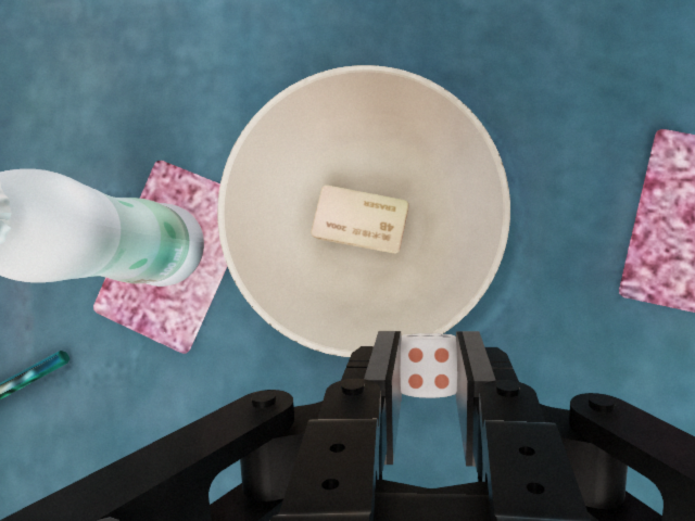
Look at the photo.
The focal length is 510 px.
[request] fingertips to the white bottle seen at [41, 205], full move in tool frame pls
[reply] 122 mm left, then 46 mm up, then 15 mm forward.
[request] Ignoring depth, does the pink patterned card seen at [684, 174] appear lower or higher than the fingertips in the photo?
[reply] Higher.
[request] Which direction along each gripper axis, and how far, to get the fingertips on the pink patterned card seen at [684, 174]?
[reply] 124 mm right, then 52 mm up, then 118 mm forward.
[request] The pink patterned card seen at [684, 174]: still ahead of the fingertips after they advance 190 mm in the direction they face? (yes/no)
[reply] No.
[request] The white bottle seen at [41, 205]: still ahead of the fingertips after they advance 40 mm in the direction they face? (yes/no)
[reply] No.
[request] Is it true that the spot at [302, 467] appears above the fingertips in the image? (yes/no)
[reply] No.
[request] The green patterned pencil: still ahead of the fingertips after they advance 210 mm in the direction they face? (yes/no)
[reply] No.
